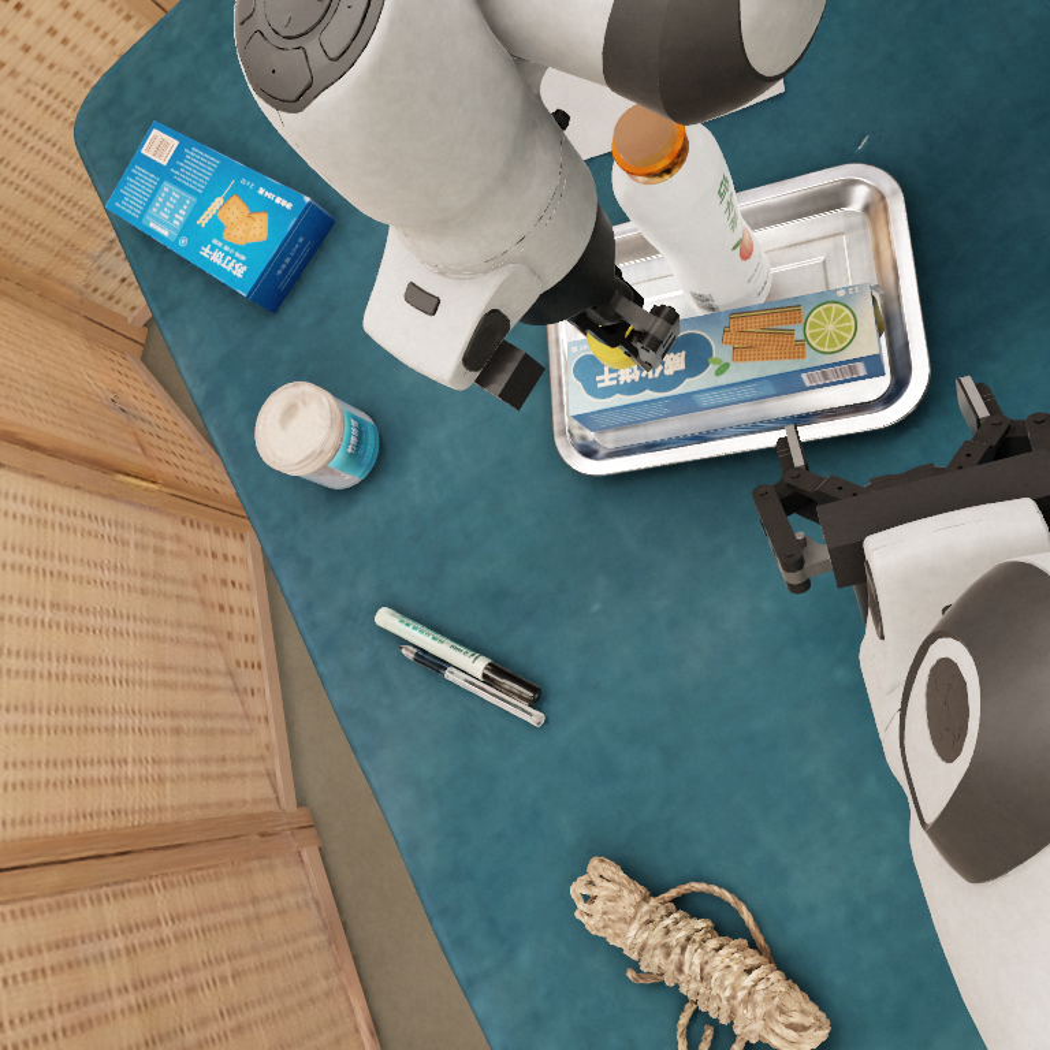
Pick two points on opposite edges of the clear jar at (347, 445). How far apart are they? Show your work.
Physical size ≈ 6.8 cm
Endpoints: (329, 487), (362, 411)
Size in pixels = sqrt((362 - 329)^2 + (487 - 411)^2) = 83 px
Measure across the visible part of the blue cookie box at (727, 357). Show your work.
Physical size ≈ 21.2 cm
Endpoints: (568, 388), (885, 327)
Size in pixels = sqrt((885 - 568)^2 + (388 - 327)^2) = 323 px
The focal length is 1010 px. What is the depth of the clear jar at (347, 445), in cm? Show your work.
Depth = focal length * physical size / size in pixels = 1010 * 6.8 / 83 = 82.7 cm
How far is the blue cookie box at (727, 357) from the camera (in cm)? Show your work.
Depth = focal length * physical size / size in pixels = 1010 * 21.2 / 323 = 66.3 cm
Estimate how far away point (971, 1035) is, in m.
0.59
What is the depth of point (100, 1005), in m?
1.13
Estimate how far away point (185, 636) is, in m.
1.50
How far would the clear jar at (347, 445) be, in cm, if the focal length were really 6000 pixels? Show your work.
Depth = focal length * physical size / size in pixels = 6000 * 6.8 / 83 = 491.6 cm
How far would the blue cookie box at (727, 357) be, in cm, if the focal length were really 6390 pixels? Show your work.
Depth = focal length * physical size / size in pixels = 6390 * 21.2 / 323 = 419.4 cm
